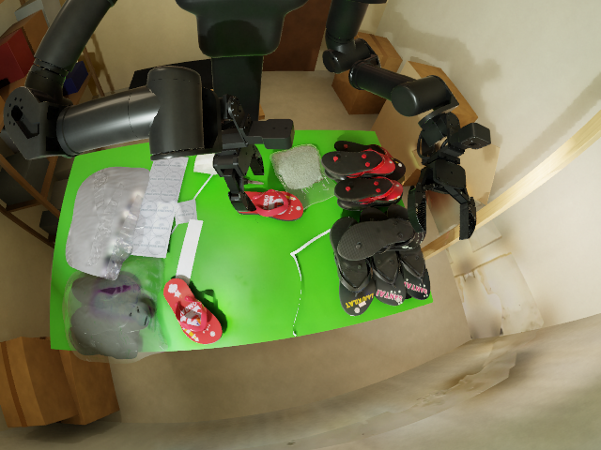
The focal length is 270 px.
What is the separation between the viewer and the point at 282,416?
105.7 cm

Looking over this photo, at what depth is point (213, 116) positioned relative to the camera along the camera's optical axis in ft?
1.178

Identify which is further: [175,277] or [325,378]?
[325,378]

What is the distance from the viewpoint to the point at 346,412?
940 mm

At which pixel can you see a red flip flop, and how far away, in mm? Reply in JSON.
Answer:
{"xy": [177, 292], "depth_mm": 544}

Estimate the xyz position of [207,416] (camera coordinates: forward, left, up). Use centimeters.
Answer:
(109.7, 48.5, -99.7)

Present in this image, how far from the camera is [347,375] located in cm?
130.8

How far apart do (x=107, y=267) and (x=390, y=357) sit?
4.808ft

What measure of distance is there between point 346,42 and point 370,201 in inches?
16.45

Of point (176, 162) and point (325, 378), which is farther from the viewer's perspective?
point (325, 378)

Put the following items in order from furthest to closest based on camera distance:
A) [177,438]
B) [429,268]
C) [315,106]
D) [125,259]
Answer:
[315,106], [429,268], [177,438], [125,259]

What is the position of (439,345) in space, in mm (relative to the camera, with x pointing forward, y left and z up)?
(1446, -882, -769)

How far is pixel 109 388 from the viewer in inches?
39.02

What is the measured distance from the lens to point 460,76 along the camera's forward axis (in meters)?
1.294

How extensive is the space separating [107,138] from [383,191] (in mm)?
604

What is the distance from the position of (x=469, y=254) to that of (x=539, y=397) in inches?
47.65

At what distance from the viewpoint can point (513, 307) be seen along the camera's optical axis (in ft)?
3.802

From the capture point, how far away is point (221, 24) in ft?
1.321
